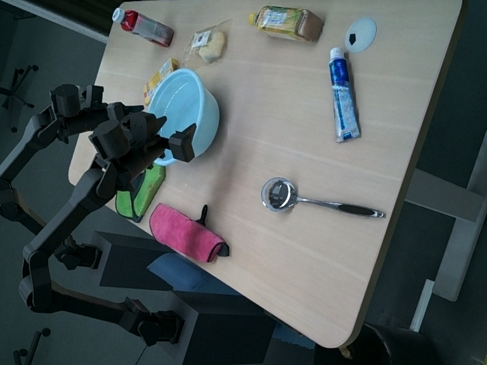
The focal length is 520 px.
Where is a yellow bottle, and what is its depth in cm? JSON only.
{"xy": [297, 28], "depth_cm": 110.8}
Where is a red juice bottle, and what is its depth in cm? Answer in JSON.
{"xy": [153, 28], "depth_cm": 154.9}
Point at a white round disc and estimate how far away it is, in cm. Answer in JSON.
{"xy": [367, 28], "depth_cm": 104.0}
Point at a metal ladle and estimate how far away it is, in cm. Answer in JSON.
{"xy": [273, 196], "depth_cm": 110.3}
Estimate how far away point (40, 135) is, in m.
1.272
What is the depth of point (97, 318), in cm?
114.2
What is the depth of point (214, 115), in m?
1.311
